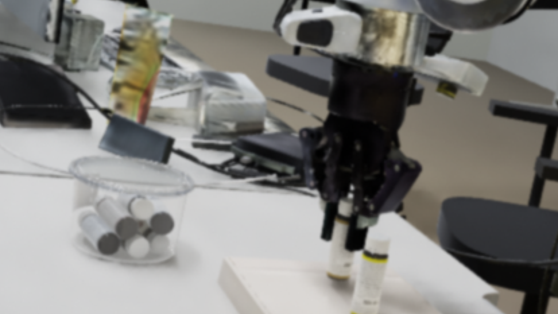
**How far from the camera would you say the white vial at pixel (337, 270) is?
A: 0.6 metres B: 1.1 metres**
B

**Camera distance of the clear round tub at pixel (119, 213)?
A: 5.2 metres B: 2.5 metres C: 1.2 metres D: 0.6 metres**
C

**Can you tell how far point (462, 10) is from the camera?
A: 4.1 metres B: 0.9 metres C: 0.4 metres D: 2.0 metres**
B

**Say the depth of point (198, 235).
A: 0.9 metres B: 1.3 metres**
B

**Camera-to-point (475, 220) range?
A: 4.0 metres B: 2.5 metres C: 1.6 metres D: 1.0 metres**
B

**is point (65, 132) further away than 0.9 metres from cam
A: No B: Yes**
B

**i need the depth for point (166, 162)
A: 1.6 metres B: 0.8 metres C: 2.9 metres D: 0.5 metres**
A

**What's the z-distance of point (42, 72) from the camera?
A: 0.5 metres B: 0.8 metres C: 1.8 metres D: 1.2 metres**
C

